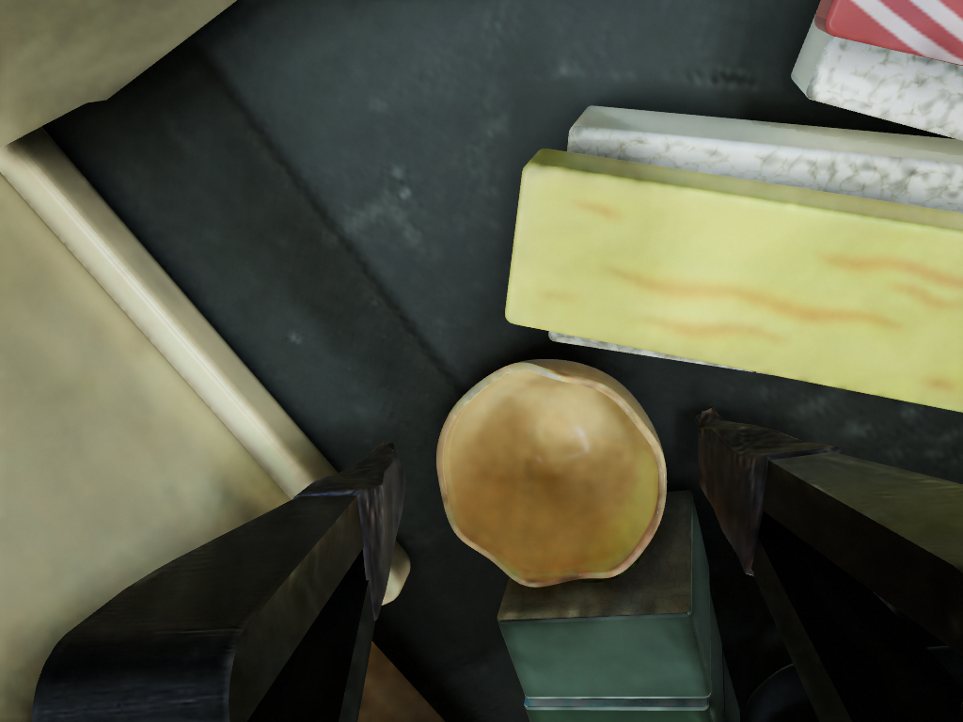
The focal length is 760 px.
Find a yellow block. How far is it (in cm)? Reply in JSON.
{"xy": [875, 262], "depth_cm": 10.0}
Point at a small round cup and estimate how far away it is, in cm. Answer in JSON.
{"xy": [516, 498], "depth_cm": 16.1}
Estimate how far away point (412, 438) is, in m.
0.175
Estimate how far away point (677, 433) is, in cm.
15.8
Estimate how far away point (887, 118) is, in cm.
10.4
